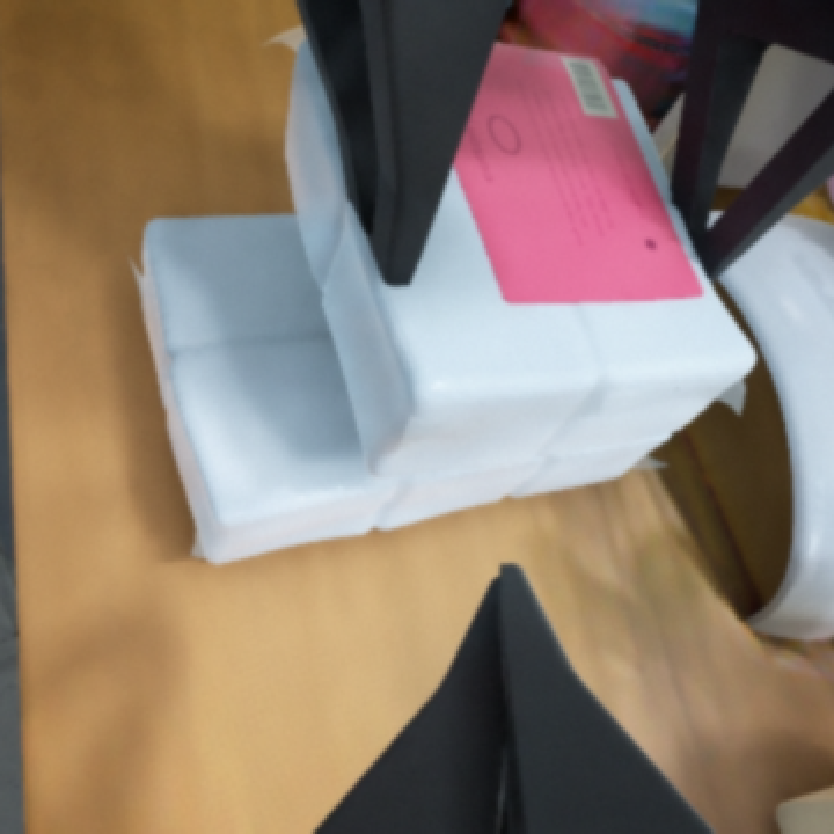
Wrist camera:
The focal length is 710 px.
Question: Give me the fingertip distance to the white cotton pad pack at pixel <561, 330>.
Answer: Approx. 6.2 centimetres

Question: Give me the fingertip distance to pixel <508, 432>.
Answer: Approx. 5.0 centimetres

Question: Give me the fingertip distance to pixel <186, 455>.
Answer: Approx. 11.1 centimetres

